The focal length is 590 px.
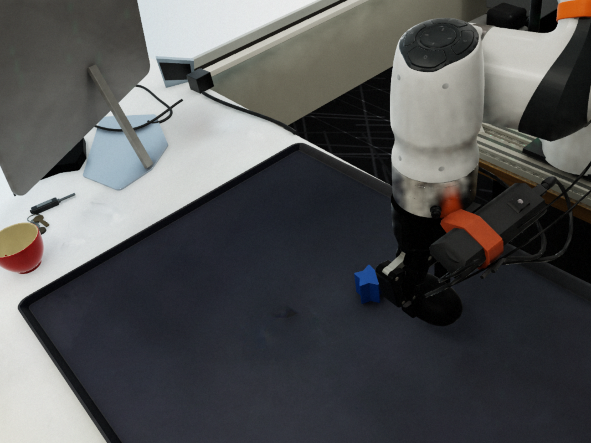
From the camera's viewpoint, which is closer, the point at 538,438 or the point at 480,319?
the point at 538,438

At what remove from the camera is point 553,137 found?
0.56m

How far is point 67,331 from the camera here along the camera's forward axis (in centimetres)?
92.1

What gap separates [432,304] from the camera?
71.0cm

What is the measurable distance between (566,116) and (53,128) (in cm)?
90.4

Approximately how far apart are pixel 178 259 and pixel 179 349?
7.62 inches

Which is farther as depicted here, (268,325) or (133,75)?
(133,75)

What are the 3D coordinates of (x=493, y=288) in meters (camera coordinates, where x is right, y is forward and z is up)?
(0.287, 0.843, -0.096)

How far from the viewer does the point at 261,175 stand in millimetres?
1153

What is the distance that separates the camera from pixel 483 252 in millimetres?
562

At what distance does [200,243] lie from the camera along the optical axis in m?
1.03

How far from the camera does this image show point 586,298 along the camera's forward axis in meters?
0.80

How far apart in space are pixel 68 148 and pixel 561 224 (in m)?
1.31

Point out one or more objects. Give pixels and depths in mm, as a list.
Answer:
- small gadget (46, 203): 1183 mm
- blue block (363, 279): 840 mm
- red cup (24, 255): 1004 mm
- desk cable (249, 112): 1341 mm

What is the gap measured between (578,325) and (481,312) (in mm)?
125

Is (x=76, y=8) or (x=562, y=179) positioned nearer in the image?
(x=562, y=179)

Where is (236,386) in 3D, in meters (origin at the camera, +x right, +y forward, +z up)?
(-0.079, 0.791, -0.221)

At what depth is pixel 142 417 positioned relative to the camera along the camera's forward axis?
77.9cm
